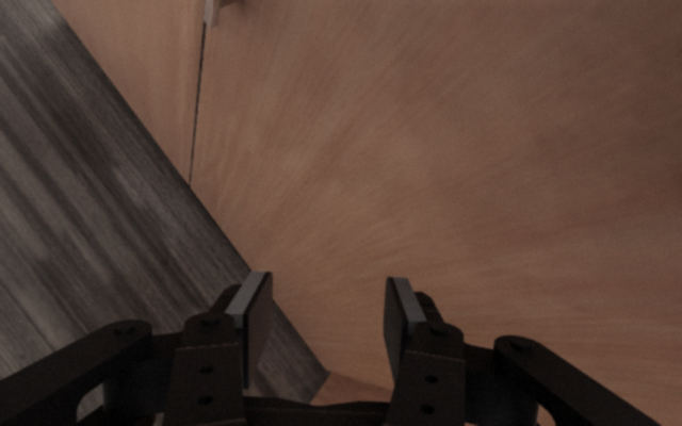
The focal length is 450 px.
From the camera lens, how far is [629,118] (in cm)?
16.6

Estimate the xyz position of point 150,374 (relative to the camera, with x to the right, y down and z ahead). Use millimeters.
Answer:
(-44, 37, 102)

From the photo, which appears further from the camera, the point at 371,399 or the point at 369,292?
the point at 371,399

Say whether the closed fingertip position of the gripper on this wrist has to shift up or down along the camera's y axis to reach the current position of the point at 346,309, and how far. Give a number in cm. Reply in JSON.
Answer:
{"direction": "down", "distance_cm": 8.8}

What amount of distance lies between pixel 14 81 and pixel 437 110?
3.054 feet

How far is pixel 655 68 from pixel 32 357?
3.036 feet

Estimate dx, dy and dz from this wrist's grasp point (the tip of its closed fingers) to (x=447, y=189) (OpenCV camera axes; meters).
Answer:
(0.069, -0.046, 0.120)

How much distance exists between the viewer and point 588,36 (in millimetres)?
161

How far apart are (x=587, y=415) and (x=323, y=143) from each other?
0.974ft

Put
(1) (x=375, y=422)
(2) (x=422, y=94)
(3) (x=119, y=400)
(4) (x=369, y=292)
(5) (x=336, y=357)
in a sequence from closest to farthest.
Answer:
(1) (x=375, y=422)
(3) (x=119, y=400)
(2) (x=422, y=94)
(4) (x=369, y=292)
(5) (x=336, y=357)

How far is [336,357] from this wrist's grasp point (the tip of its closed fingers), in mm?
628

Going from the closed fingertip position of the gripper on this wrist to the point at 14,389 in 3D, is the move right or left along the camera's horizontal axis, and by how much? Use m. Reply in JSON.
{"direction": "left", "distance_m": 0.055}

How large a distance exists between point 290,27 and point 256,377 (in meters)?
0.738

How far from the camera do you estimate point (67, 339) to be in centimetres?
78.3

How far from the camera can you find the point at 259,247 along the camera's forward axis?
715mm

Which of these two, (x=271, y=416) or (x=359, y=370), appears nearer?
(x=271, y=416)

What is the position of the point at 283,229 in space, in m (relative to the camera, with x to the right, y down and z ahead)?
(-0.072, 0.021, 0.563)

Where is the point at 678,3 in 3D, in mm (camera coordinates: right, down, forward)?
(103, -64, 136)

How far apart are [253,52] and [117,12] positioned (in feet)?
1.087

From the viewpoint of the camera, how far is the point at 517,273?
0.872 ft

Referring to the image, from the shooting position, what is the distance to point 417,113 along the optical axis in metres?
0.253

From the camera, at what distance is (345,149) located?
336 mm

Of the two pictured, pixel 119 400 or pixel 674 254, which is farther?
pixel 674 254

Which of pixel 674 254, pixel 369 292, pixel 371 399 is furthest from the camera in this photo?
pixel 371 399

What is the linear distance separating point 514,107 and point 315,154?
7.98 inches

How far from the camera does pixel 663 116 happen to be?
6.19 inches

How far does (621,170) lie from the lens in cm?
18.0
